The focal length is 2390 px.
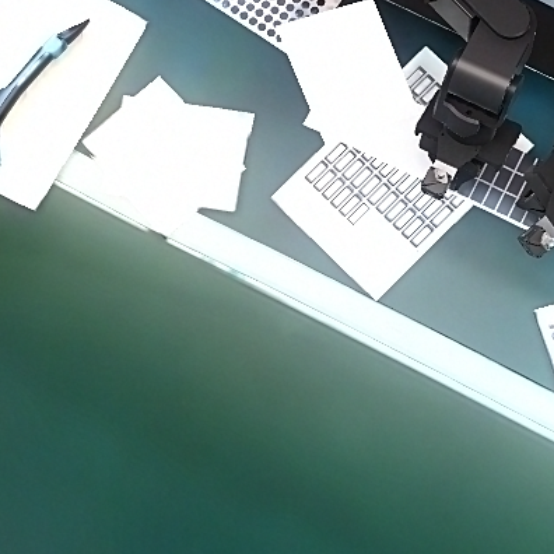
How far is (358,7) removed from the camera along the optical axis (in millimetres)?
2709

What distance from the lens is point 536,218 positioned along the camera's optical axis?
2637 mm

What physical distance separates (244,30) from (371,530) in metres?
0.588

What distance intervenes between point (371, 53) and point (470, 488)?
0.505 metres

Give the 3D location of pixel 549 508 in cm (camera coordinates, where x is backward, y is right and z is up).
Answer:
(-256.0, 29.2, -24.8)

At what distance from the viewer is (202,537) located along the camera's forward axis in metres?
2.574

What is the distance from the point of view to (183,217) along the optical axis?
104.64 inches

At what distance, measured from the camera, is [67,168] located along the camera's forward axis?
8.799 ft

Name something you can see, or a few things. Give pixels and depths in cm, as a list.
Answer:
- white paper sheet (365, 72): 268.8 cm
- white frame sticker sheet (325, 204): 265.4 cm

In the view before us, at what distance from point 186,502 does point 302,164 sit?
0.400 m

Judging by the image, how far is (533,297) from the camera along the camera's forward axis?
2617 mm

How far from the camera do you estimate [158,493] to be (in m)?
2.589

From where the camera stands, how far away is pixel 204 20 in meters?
2.719

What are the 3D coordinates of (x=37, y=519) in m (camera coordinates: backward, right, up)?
(-2.589, -0.259, -0.262)

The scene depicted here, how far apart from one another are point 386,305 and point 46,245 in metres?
0.385
